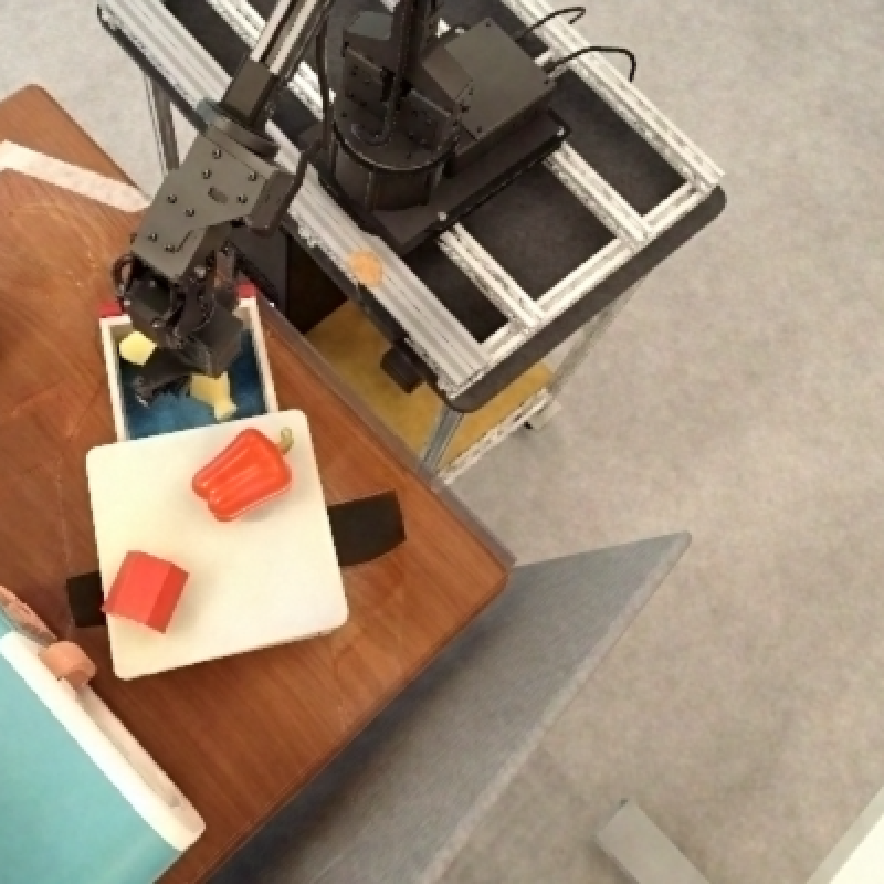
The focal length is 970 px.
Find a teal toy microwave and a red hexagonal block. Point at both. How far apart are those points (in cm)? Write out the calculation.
Teal toy microwave: pixel (65, 803), depth ≈ 52.5 cm
Red hexagonal block: pixel (151, 595), depth ≈ 57.5 cm
Difference in the image plane ≈ 11.1 cm
Depth difference = 57.5 - 52.5 = 5.0 cm
Distance = sqrt(difference in the image plane^2 + depth difference^2) = sqrt(11.1^2 + 5.0^2) = 12.2 cm
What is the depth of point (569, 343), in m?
1.562
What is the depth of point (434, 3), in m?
0.638
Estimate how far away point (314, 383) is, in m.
0.780
